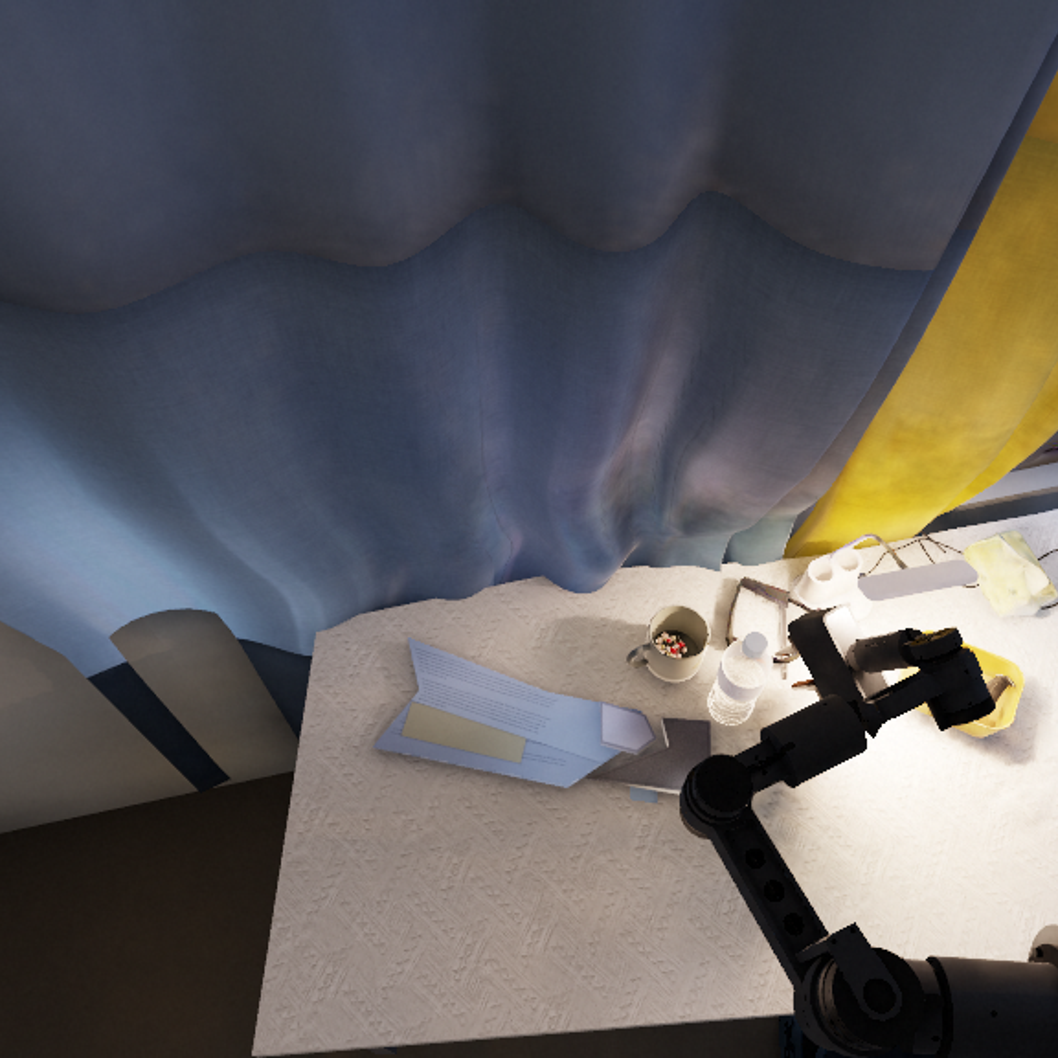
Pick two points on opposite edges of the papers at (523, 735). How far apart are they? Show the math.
Physical span ≈ 29.3 cm
Endpoints: (411, 699), (605, 761)
Span in pixels = √((605 - 411)² + (761 - 699)²) = 204 px
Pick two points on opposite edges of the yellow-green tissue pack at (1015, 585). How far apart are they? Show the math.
Physical span ≈ 13.0 cm
Endpoints: (985, 538), (1033, 613)
Span in pixels = √((1033 - 985)² + (613 - 538)²) = 89 px
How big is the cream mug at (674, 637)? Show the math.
Physical span ≈ 11.3 cm
Endpoints: (656, 675), (690, 607)
Span in pixels = √((690 - 656)² + (675 - 607)²) = 76 px
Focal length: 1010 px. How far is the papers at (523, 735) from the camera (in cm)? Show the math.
Depth = focal length · physical span / span in pixels = 1010 · 29.3 / 204 = 145.1 cm
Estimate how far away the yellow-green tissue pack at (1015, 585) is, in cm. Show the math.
Depth = focal length · physical span / span in pixels = 1010 · 13.0 / 89 = 147.5 cm
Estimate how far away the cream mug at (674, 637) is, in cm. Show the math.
Depth = focal length · physical span / span in pixels = 1010 · 11.3 / 76 = 150.2 cm
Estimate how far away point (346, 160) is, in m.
0.74
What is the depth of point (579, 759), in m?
1.42
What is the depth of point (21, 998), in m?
1.98
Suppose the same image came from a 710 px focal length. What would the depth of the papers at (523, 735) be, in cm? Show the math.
Depth = focal length · physical span / span in pixels = 710 · 29.3 / 204 = 102.0 cm
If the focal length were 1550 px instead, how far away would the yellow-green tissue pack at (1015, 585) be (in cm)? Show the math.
Depth = focal length · physical span / span in pixels = 1550 · 13.0 / 89 = 226.4 cm
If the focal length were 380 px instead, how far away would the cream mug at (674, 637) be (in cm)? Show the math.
Depth = focal length · physical span / span in pixels = 380 · 11.3 / 76 = 56.5 cm
